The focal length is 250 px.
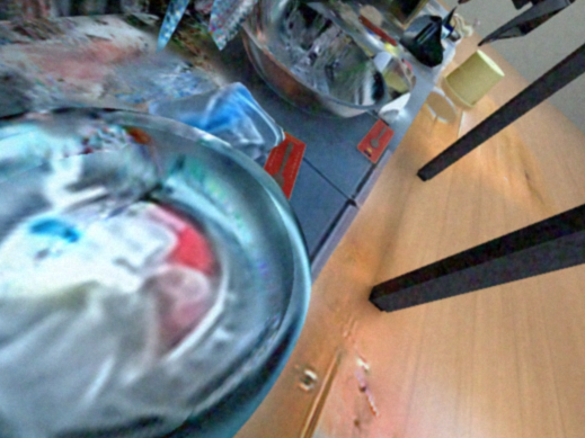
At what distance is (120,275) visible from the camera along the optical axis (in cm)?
18.1

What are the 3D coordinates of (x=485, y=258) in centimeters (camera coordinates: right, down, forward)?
(26.1, 5.4, 33.3)

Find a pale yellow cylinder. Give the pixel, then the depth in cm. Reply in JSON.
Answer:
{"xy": [480, 70], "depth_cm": 157.4}

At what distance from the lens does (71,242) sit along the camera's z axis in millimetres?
178

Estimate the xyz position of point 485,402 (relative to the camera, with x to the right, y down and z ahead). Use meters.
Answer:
(0.410, 0.392, 0.513)

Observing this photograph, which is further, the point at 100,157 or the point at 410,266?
the point at 410,266

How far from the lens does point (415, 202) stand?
0.781 meters

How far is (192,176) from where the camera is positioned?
0.229 m

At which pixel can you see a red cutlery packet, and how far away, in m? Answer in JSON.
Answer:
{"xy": [380, 135], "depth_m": 0.484}

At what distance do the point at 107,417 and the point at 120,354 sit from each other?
0.112 ft

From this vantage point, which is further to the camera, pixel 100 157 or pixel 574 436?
pixel 574 436

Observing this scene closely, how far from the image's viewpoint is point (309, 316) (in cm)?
43.1

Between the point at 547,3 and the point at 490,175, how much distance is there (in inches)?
44.42

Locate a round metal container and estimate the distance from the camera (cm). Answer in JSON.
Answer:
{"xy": [319, 80], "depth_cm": 48.3}

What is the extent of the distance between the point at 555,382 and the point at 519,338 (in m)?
0.136

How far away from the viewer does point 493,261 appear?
32.2 centimetres

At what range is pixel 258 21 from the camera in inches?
16.71

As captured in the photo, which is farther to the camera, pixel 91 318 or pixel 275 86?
pixel 275 86

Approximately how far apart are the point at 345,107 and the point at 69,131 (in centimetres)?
30.9

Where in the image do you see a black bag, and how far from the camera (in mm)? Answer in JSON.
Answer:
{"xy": [427, 30], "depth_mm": 829}

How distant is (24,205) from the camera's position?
0.167 metres
